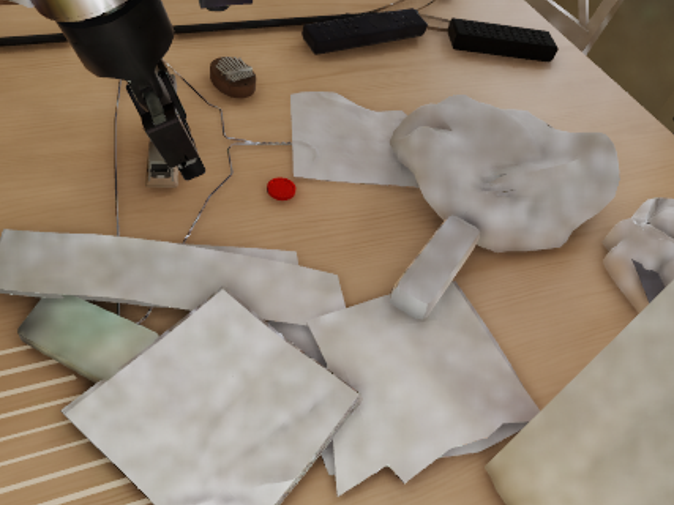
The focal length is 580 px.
| the folded white napkins at pixel (194, 415) camera distance | 450 mm |
| the long paper strip at pixel (32, 262) depth (from camera) | 495 mm |
| the white napkin at pixel (466, 395) camera depth | 494 mm |
| how much farther the spot at pixel (523, 24) is than the spot at pixel (494, 417) | 516 mm |
| the spot at pixel (581, 182) depth value | 649 mm |
| camera depth of the spot at pixel (523, 5) | 1052 mm |
| measured distance the white napkin at pixel (466, 395) to the folded white napkins at pixel (194, 415) | 224 mm |
